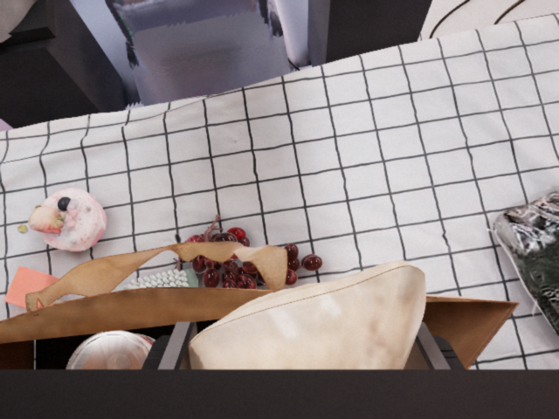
[request] Depth estimate for point (451, 353), please.
[reply] 0.179 m
[request] Which of point (433, 308) and point (82, 226) is the camera farther from?
[reply] Point (82, 226)
[request] Looking at this photo, what's the depth of the round pink toy at pixel (57, 216)?
[reply] 0.547 m
[request] From the camera, how far is point (222, 4)?
[reply] 0.694 m
